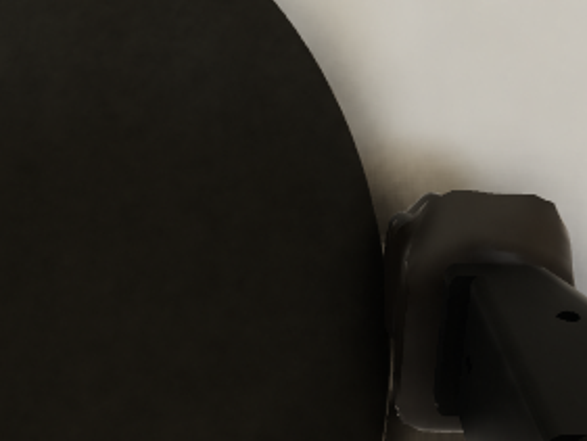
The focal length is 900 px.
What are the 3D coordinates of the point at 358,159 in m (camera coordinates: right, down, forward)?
(0.007, -0.006, 0.092)

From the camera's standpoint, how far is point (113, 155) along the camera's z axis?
0.095m

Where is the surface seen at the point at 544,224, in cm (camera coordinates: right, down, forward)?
(2.1, 0.0, 7.6)

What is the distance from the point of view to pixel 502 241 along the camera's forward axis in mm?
74

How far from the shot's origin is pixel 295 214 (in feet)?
0.299

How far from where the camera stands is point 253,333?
3.51 inches

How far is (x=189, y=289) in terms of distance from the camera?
3.58 inches

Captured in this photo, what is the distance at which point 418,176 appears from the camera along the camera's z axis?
0.313ft

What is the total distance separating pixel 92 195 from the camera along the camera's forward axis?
0.095 meters

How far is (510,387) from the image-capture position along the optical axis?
0.204 ft

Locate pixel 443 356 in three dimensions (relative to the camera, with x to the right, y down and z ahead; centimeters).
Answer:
(1.2, 1.1, 7.6)

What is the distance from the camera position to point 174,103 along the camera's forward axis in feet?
0.314
